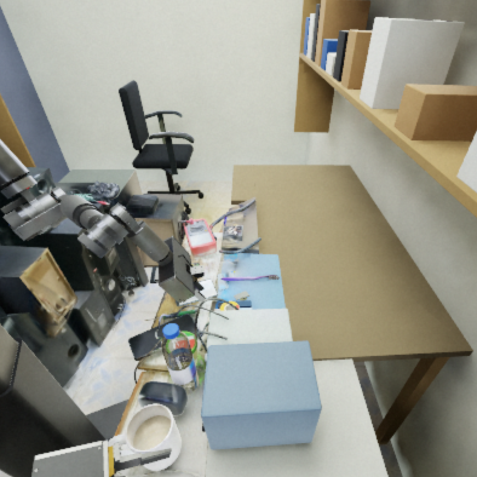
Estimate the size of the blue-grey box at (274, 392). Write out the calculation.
True size ~ 20.3 cm
Edges: (202, 398), (318, 390)
Size in pixels = sqrt((318 - 202)**2 + (398 - 390)**2) = 116 px
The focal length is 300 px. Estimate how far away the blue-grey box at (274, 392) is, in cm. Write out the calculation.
Distance = focal length * true size / size in pixels = 300 * 20.3 / 116 = 52.5 cm
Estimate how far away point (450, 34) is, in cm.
73.3
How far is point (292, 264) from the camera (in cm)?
102.3
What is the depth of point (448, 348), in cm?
78.9
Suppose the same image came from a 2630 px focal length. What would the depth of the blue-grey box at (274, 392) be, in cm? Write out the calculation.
Distance = focal length * true size / size in pixels = 2630 * 20.3 / 116 = 460.2 cm
